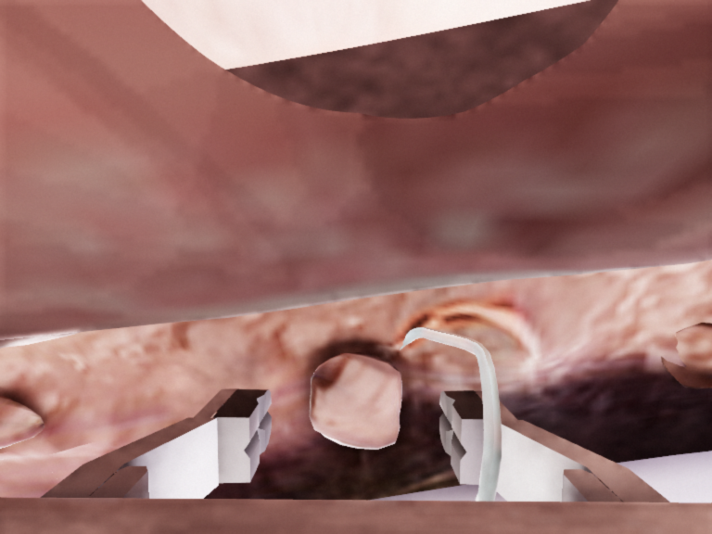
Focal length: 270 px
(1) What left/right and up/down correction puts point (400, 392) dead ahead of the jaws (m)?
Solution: right by 0.016 m; up by 0.001 m
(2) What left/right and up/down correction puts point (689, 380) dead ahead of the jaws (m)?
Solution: right by 0.116 m; up by 0.007 m
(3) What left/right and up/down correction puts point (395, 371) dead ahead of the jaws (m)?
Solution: right by 0.014 m; up by 0.010 m
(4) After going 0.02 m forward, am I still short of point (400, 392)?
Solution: nope
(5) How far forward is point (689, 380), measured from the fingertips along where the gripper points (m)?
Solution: ~0.005 m
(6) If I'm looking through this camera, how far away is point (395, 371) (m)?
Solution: ~0.094 m
